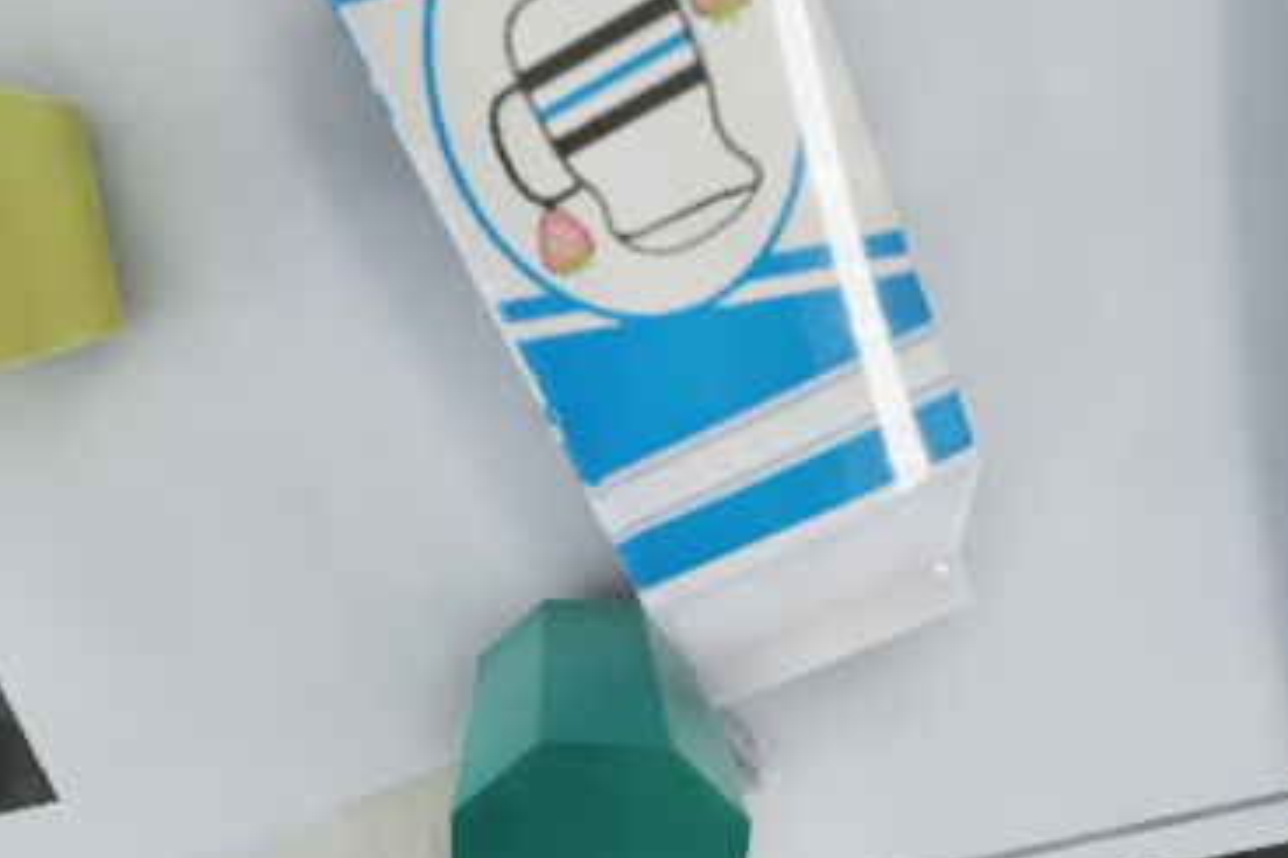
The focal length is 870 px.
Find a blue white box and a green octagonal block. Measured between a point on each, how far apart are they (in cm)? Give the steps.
Blue white box: pixel (663, 141), depth ~ 7.7 cm
Green octagonal block: pixel (610, 754), depth ~ 10.2 cm
Gap across the image ~ 6.1 cm
Depth gap = 10.2 - 7.7 = 2.5 cm
Total distance = sqrt(gap across the image**2 + depth gap**2) = sqrt(6.1**2 + 2.5**2) = 6.6 cm
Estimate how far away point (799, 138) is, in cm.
7.7
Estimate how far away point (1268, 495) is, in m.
0.132
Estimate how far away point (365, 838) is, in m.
0.155
